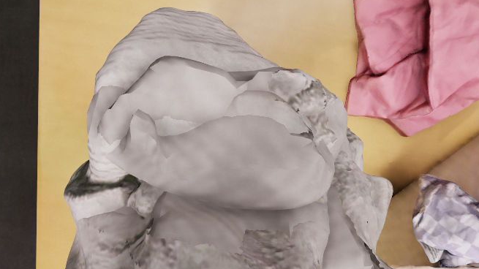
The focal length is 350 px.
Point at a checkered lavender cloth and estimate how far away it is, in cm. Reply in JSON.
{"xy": [449, 214], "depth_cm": 35.0}
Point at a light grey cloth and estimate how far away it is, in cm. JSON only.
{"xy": [251, 175], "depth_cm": 13.0}
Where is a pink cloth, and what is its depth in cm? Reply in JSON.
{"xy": [464, 36], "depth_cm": 37.4}
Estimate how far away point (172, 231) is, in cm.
11.9
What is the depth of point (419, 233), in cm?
36.0
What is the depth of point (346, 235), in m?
0.140
